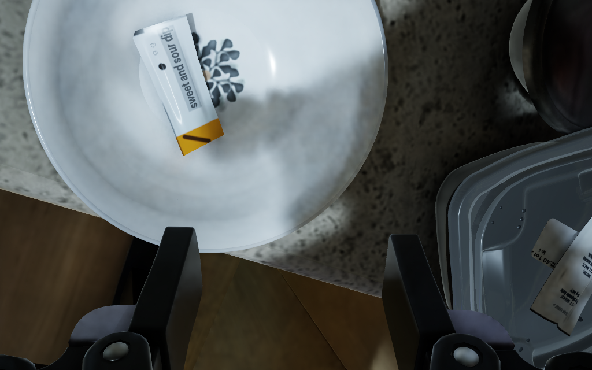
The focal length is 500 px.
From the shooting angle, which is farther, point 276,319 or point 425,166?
point 276,319

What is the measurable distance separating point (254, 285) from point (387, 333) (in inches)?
17.65

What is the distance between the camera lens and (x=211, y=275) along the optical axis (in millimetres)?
1233

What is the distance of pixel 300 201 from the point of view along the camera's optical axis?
0.780 feet

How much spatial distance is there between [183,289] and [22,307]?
117.8cm

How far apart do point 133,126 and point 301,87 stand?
0.291 feet

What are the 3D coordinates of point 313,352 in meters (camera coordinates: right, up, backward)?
(0.025, -0.247, -0.731)

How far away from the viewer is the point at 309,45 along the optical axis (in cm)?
25.3

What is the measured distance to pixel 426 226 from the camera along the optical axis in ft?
1.103

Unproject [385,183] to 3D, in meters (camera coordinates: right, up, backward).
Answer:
(0.057, 0.001, -0.317)

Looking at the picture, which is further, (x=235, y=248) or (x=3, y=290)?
(x=3, y=290)

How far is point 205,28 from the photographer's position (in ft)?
0.825

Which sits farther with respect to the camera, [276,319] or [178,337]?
[276,319]

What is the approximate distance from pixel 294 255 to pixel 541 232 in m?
0.144

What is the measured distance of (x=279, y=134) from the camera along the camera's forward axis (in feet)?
0.882

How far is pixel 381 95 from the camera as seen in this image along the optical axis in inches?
9.03

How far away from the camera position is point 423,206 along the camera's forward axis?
1.086 feet
